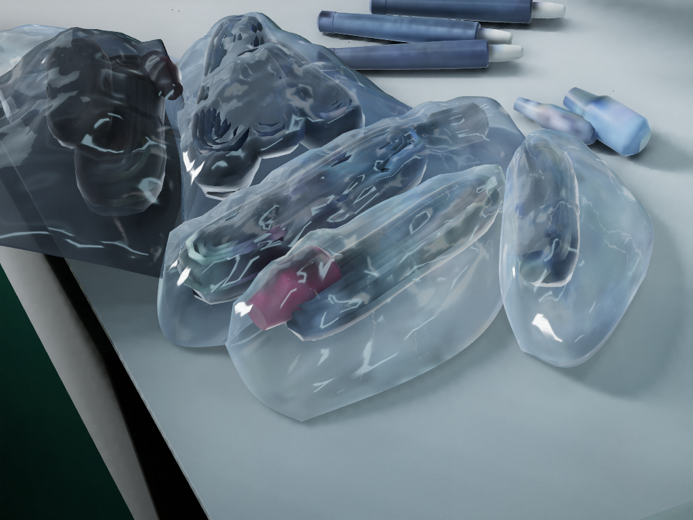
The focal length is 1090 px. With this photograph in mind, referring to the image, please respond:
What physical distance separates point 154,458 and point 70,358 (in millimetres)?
159

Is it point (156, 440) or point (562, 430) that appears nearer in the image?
point (562, 430)

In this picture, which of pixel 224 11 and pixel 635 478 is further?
pixel 224 11

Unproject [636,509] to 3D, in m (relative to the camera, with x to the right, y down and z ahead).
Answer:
(0.119, 0.103, 0.448)

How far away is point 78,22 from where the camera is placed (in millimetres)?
725

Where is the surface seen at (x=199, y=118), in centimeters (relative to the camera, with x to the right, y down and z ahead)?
(-7.9, -7.6, 58.8)

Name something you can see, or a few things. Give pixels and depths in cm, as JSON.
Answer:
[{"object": "clear bag", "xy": [412, 300], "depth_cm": 50.9}]

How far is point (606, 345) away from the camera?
509 millimetres

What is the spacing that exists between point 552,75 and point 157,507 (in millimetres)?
346

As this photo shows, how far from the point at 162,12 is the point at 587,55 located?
0.919 feet

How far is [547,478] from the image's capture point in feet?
1.512

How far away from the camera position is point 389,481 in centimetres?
46.4

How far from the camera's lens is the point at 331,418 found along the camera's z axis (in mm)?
489

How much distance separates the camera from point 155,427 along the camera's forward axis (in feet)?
1.918

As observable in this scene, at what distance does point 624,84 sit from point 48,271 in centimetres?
35.0

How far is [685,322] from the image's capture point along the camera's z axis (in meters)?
0.516

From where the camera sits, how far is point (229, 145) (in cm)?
56.5

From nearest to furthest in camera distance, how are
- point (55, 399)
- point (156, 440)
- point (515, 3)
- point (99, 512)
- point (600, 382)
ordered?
point (600, 382)
point (156, 440)
point (515, 3)
point (99, 512)
point (55, 399)
